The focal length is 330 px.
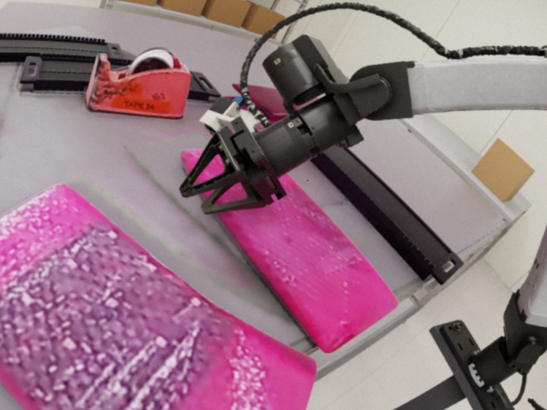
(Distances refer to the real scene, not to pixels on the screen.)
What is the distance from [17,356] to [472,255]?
161.7 cm

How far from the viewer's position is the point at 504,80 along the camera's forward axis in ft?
0.794

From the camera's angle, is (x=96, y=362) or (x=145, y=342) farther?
(x=145, y=342)

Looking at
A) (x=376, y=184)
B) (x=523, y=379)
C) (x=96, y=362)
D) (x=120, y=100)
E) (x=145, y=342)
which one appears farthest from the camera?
(x=376, y=184)

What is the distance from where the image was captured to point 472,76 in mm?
256

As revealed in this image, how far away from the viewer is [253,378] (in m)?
0.250

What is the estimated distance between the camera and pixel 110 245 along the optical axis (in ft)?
0.937

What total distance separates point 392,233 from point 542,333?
0.339 metres

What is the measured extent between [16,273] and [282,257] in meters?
0.292

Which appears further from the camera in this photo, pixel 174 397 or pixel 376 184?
pixel 376 184

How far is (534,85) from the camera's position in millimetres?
227

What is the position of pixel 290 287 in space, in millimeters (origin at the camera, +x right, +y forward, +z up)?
(19, 366, -95)

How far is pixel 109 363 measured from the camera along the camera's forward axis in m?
0.206

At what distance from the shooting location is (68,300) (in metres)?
0.227

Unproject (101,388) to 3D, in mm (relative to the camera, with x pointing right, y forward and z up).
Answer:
(-128, 189, -130)

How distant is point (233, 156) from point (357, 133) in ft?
0.470

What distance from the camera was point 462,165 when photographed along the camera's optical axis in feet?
5.464

